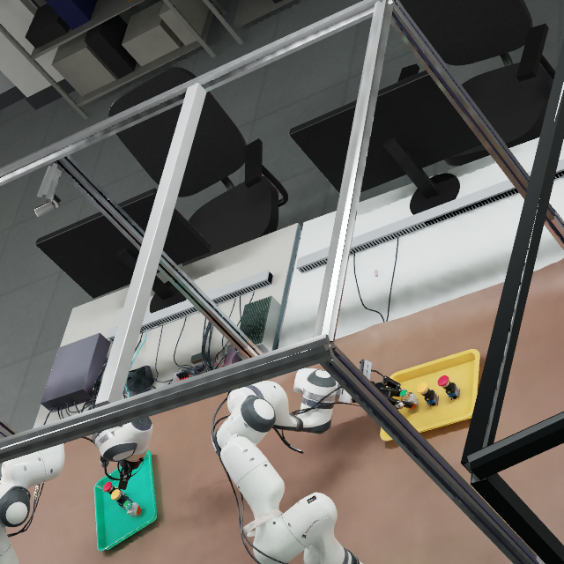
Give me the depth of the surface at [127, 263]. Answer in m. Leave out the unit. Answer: 5.59
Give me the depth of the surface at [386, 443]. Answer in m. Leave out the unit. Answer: 4.46
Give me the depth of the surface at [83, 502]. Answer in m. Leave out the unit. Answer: 5.19
